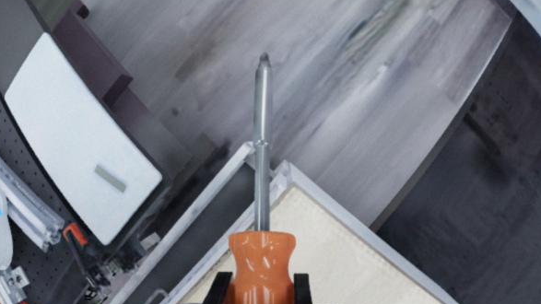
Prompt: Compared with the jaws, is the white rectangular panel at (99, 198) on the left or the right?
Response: left

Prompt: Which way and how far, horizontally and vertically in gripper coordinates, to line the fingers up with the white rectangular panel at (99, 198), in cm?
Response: left by 25.8, down by 2.5

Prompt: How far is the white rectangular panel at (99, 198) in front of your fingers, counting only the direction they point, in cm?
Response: 24.8

